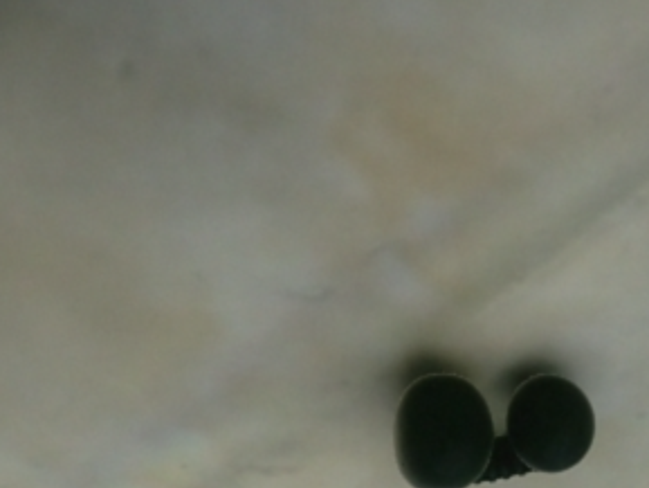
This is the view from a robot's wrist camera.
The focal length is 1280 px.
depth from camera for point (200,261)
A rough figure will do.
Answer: ~16 centimetres.
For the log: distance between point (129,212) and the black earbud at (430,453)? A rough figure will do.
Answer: ~5 centimetres.
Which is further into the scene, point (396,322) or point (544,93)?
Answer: Point (396,322).
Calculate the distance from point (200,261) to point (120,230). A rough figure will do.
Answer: ~1 centimetre.
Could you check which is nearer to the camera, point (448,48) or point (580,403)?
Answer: Point (448,48).
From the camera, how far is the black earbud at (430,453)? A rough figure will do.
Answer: ~17 centimetres.
